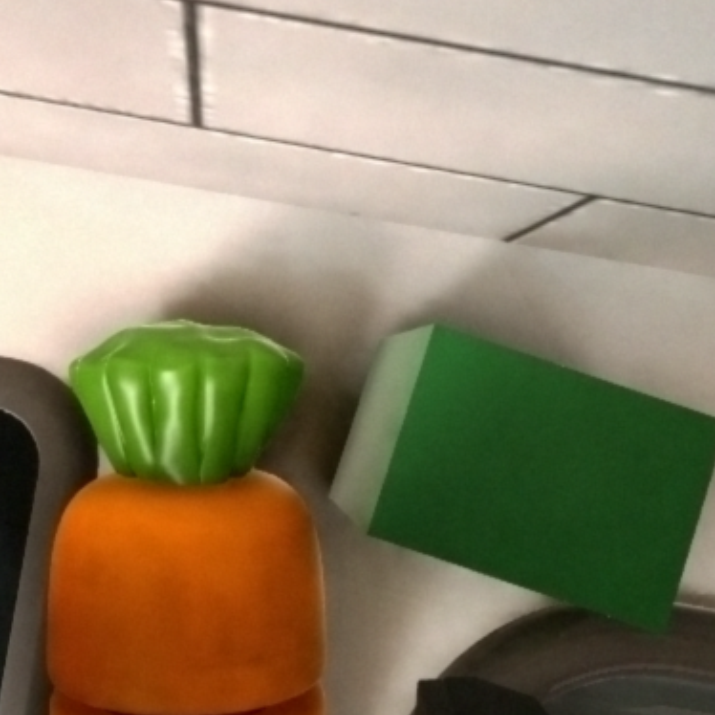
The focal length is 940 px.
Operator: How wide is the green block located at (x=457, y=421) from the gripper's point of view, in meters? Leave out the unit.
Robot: 0.026
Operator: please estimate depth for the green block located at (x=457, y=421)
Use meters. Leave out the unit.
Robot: 0.111
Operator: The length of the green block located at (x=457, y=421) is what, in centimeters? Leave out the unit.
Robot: 4.6
